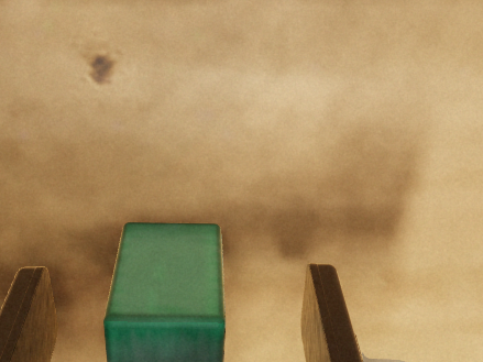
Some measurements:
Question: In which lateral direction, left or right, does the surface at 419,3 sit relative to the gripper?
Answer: right

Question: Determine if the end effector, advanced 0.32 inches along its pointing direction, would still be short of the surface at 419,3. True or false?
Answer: true

